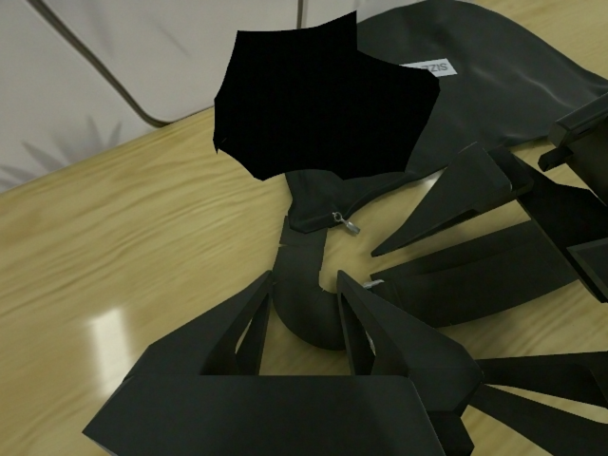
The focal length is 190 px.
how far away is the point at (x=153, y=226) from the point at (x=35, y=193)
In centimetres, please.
12.5 centimetres
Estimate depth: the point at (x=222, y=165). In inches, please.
7.4 inches
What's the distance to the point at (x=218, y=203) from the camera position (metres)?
0.173 metres
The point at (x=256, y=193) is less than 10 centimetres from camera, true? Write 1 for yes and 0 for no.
0
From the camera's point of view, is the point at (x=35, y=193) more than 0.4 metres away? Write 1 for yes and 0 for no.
0
